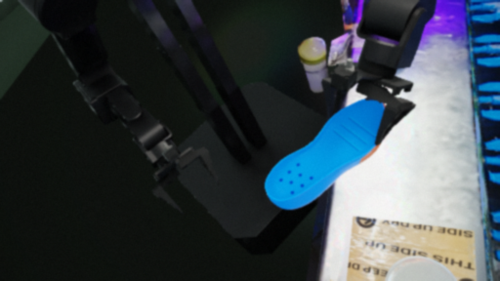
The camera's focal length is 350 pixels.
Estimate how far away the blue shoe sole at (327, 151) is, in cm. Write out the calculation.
True size ≈ 7.3 cm
Edge pixels: (316, 137), (344, 173)
Size in the image = √((344 - 316)² + (173 - 137)²) = 46 px
Depth = focal length × true size / size in the image = 350 × 7.3 / 46 = 55.5 cm
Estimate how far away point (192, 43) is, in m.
1.055
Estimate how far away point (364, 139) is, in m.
0.551
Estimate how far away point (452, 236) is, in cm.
53.6
